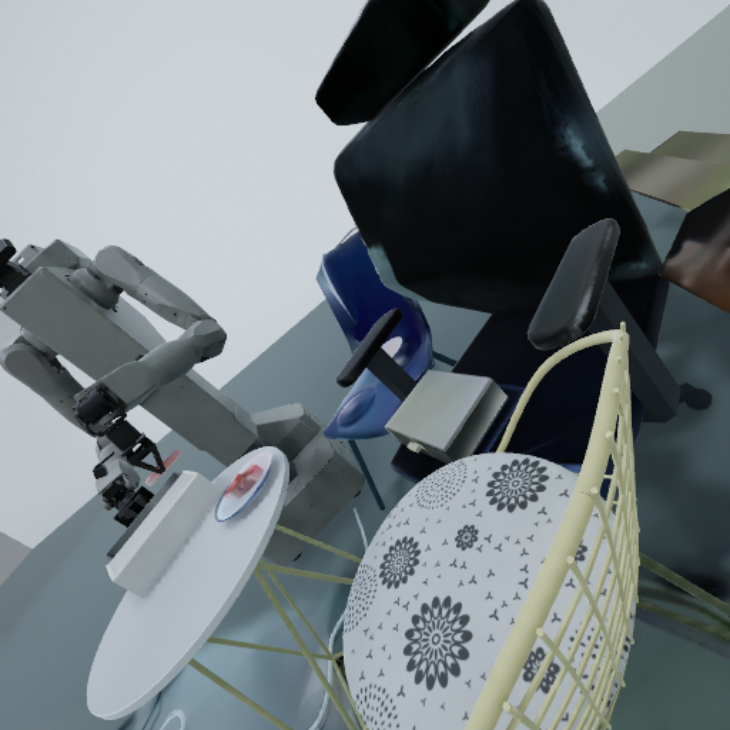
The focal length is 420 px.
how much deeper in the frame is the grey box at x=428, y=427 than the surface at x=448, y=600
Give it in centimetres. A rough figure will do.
32cm
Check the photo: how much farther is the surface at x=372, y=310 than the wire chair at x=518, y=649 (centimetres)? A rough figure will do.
128cm
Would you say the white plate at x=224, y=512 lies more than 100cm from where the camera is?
no
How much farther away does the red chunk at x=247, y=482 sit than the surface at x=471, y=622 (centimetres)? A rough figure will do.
31cm
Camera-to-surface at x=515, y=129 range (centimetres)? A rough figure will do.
74cm
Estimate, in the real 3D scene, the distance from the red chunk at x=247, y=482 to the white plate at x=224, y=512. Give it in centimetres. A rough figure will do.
8cm
